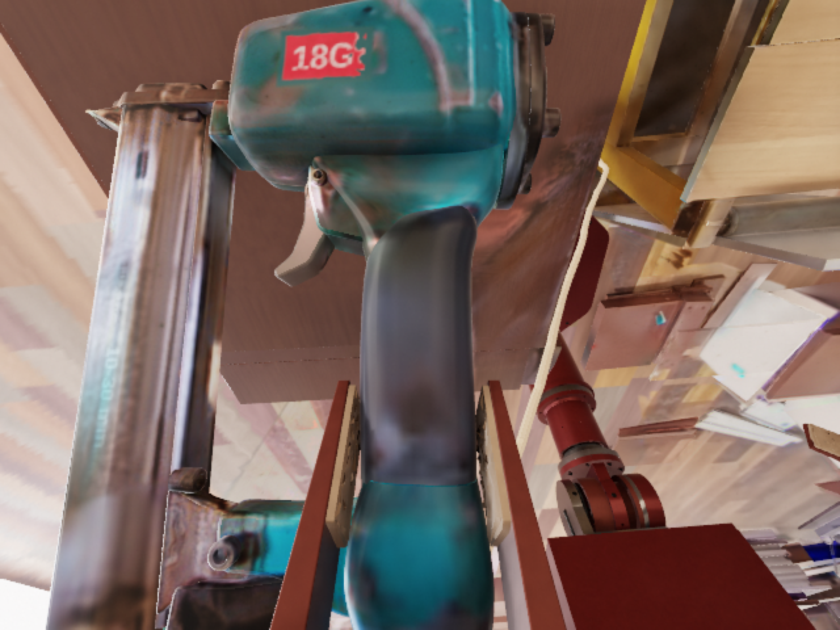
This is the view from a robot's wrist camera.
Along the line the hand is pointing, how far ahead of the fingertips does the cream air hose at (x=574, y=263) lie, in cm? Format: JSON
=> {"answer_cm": 26.2}
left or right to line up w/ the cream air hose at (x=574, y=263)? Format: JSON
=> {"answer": "right"}
